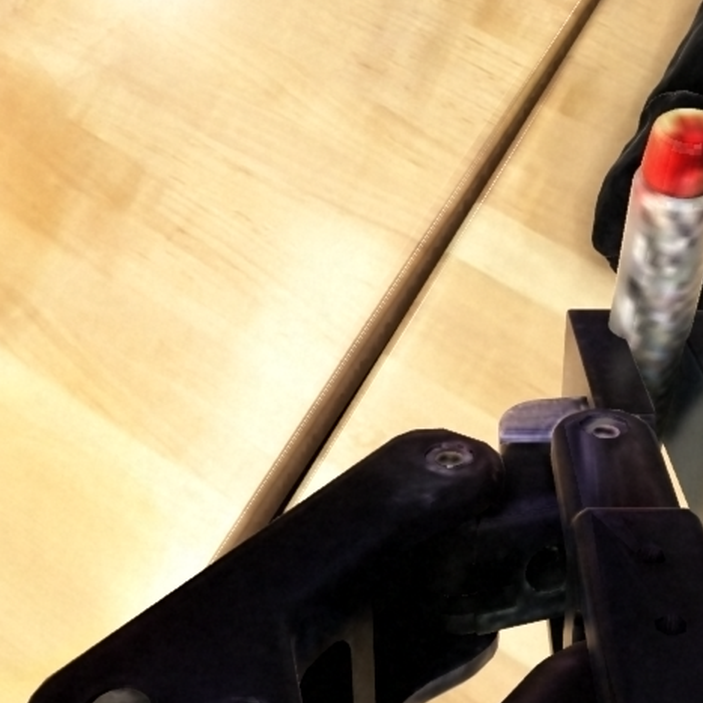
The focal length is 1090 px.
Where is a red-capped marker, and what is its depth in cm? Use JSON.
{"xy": [663, 259], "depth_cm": 14.2}
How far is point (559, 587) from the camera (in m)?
0.13
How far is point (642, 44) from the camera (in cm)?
48.1
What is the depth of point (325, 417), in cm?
48.1
